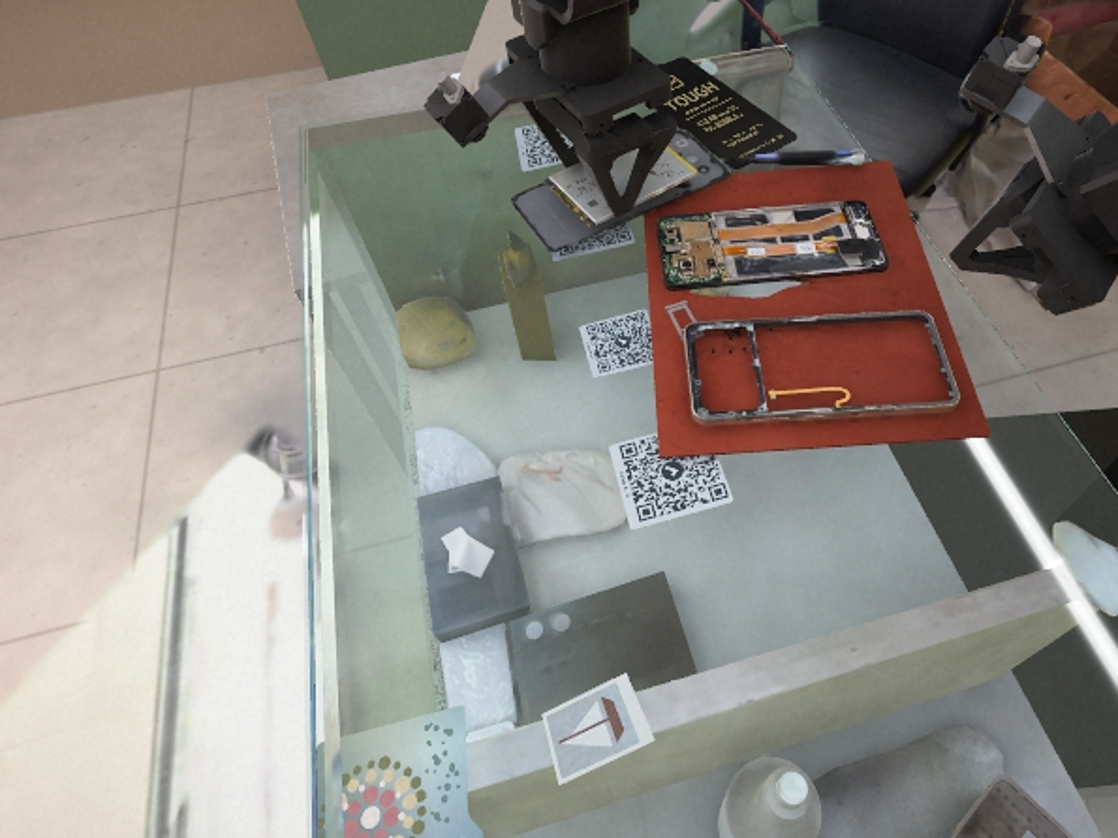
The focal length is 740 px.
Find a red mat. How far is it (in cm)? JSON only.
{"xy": [795, 186], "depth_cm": 58.9}
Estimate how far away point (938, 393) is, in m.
0.474
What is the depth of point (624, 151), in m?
0.467
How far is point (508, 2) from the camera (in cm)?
98.1
